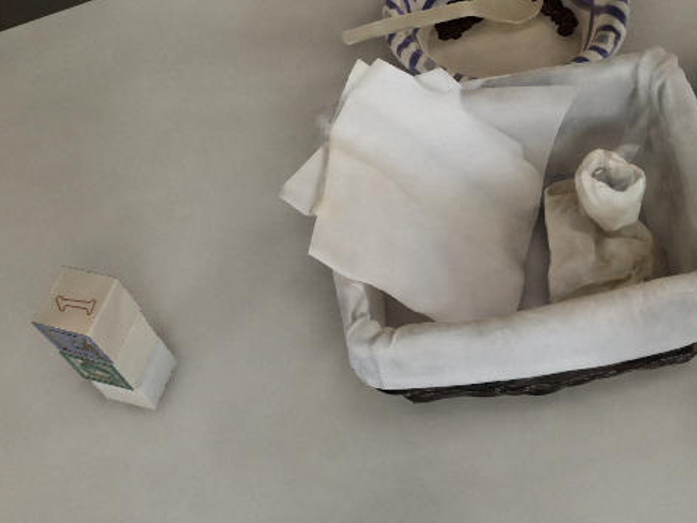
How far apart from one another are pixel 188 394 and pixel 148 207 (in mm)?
131

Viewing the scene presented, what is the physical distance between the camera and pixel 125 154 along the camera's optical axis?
0.566m

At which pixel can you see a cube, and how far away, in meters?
[75,320], 0.394 meters

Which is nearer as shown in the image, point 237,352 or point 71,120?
point 237,352

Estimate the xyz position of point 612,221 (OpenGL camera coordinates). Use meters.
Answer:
(0.128, 0.019, -0.424)

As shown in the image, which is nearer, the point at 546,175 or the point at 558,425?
the point at 558,425

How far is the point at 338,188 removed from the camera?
1.339 ft

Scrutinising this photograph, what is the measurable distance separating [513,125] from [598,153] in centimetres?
4.3

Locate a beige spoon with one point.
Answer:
(492, 8)

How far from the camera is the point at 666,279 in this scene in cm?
36.7

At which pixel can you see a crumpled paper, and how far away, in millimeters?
[583,226], 444 millimeters

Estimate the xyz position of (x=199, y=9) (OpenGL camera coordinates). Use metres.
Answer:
(-0.105, 0.178, -0.629)

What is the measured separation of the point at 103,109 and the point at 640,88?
0.344 m

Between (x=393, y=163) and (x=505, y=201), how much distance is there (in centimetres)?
7.0

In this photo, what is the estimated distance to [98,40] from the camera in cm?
62.6

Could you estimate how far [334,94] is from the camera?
0.569m

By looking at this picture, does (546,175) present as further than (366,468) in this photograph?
Yes

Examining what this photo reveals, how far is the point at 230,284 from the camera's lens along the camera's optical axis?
503 millimetres

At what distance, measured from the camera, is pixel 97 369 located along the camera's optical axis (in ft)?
1.403

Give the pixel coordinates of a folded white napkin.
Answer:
(464, 219)

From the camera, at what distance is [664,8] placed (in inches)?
22.46
